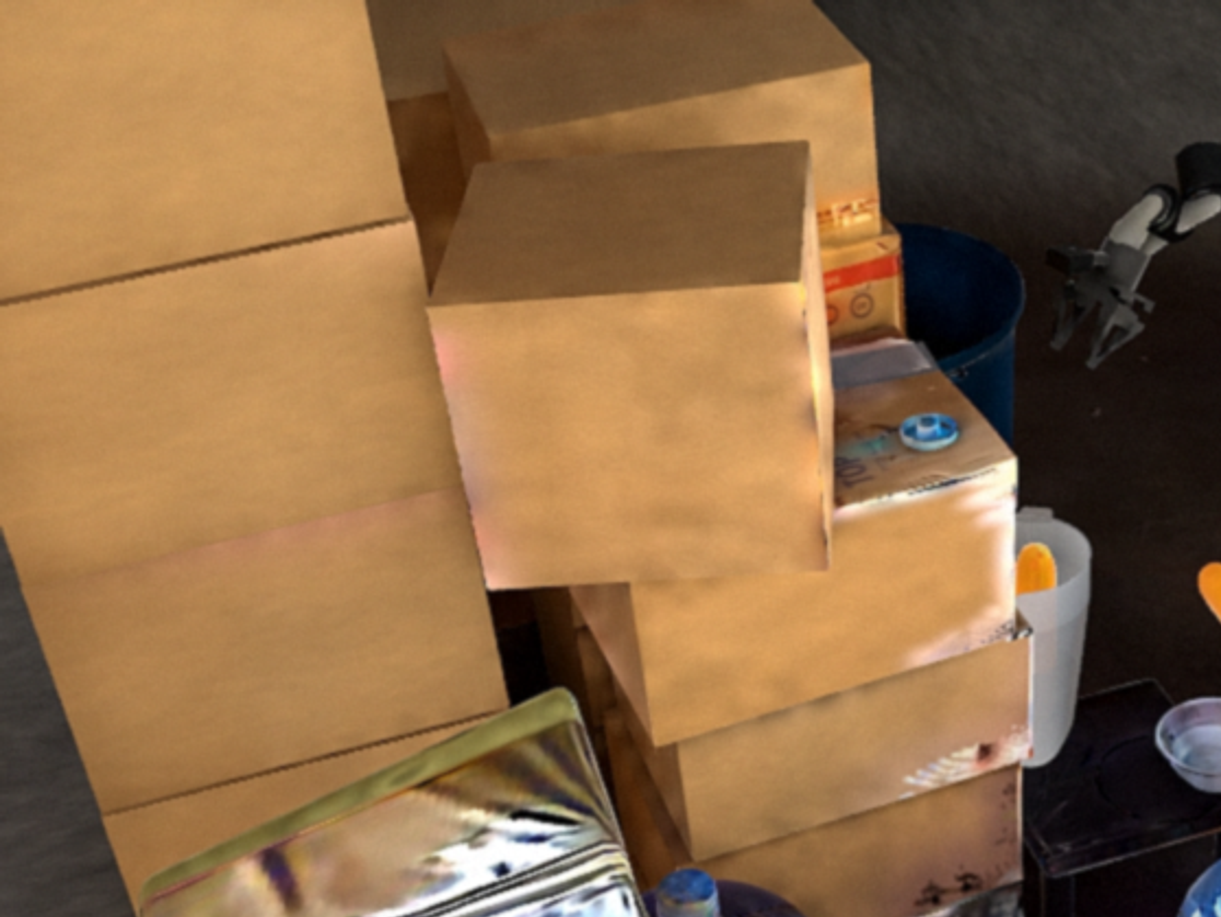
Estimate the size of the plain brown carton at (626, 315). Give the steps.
Actual span ≈ 41.6 cm
Opposite edges: (615, 153), (646, 579)
Span in pixels = √((646 − 615)² + (579 − 153)²) = 427 px
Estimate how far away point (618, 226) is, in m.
2.027
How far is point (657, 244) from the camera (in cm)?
199.1
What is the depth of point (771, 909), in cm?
230.7
